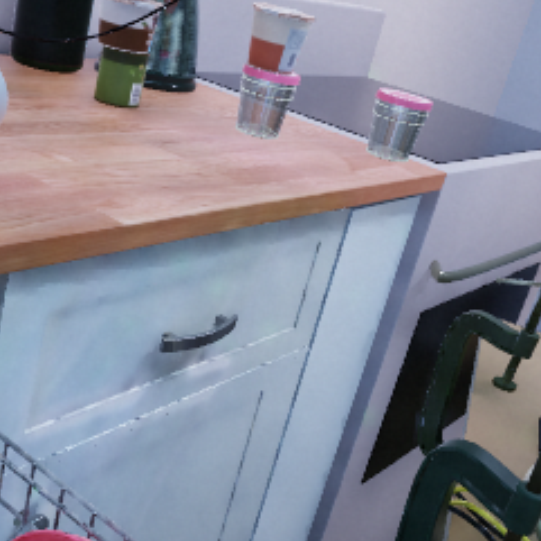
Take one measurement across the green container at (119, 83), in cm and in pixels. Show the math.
Physical size ≈ 7.6 cm
Edges: (115, 107), (125, 52)
Apparent size = sqrt((125 - 115)^2 + (107 - 52)^2) = 56 px
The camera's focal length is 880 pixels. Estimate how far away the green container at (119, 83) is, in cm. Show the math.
Depth = focal length * physical size / apparent size = 880 * 7.6 / 56 = 119.4 cm
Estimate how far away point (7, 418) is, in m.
0.801
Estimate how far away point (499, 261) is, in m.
1.494
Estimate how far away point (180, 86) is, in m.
1.439
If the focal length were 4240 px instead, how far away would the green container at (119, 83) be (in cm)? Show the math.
Depth = focal length * physical size / apparent size = 4240 * 7.6 / 56 = 575.4 cm
